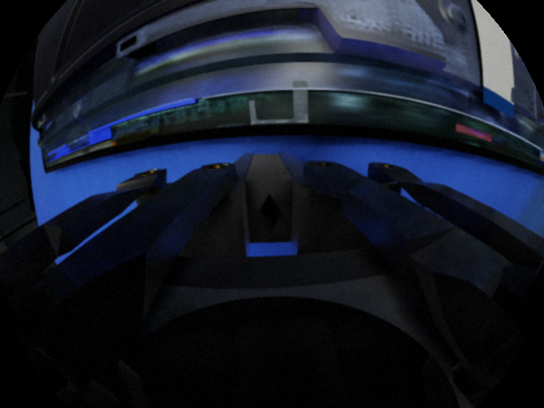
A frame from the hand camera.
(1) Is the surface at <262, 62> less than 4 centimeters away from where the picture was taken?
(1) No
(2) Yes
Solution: 1
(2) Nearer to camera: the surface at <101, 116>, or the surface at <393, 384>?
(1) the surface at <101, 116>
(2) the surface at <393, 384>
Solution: 2
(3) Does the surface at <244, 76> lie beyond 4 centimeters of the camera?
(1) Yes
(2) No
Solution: 1
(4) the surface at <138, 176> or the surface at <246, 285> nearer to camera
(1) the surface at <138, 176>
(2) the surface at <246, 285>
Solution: 2
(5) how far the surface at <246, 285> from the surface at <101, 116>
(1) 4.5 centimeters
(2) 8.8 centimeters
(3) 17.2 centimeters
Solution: 3
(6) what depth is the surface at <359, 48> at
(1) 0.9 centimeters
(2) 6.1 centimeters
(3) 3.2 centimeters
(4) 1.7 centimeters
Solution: 2
